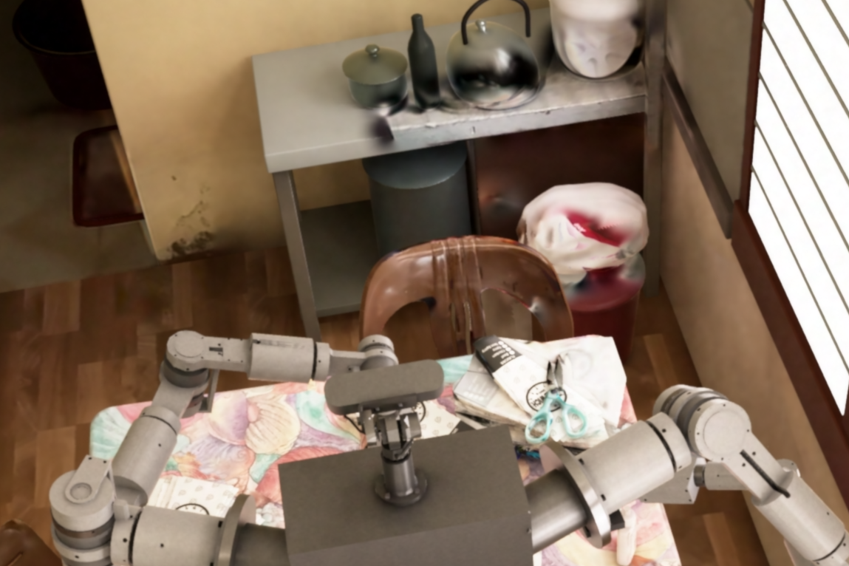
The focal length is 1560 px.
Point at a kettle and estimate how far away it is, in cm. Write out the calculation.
Position in the image: (476, 59)
Edge pixels: (445, 58), (529, 45)
Size in the image = sqrt((529 - 445)^2 + (58 - 45)^2) = 85 px
Physical size ≈ 21.2 cm
Depth = focal length * physical size / size in the image = 1560 * 21.2 / 85 = 389.1 cm
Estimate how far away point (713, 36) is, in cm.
338.7
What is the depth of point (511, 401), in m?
2.986
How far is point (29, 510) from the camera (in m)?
4.043
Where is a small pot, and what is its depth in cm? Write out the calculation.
Position in the image: (376, 89)
Edge pixels: (374, 44), (374, 108)
Size in the image = 108 - 44 = 64 px
Physical size ≈ 15.7 cm
Depth = focal length * physical size / size in the image = 1560 * 15.7 / 64 = 382.7 cm
